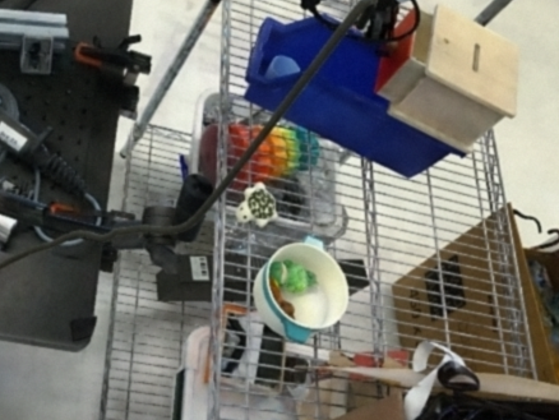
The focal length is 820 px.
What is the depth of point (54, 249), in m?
1.02
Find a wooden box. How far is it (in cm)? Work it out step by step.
Position in the image: (463, 73)
Edges: (390, 46), (516, 113)
Apparent size = √((516 - 390)² + (113 - 46)²) = 143 px
True size ≈ 20.6 cm
Distance = focal length × true size / apparent size = 820 × 20.6 / 143 = 118.1 cm
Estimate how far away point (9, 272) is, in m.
0.99
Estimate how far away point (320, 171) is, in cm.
192.8
